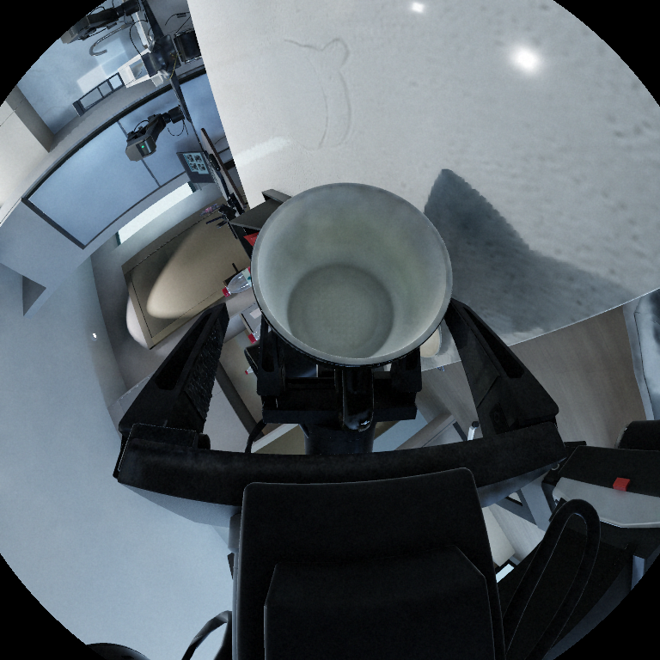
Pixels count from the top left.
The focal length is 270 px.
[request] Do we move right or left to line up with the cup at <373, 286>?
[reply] right
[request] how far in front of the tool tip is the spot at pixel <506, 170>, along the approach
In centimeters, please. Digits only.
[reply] 1.3
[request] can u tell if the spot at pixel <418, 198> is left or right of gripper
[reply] right
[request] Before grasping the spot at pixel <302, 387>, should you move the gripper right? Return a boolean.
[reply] False
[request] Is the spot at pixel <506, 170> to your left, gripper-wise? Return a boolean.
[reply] False
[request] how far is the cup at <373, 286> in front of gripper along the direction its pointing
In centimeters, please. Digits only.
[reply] 6.9
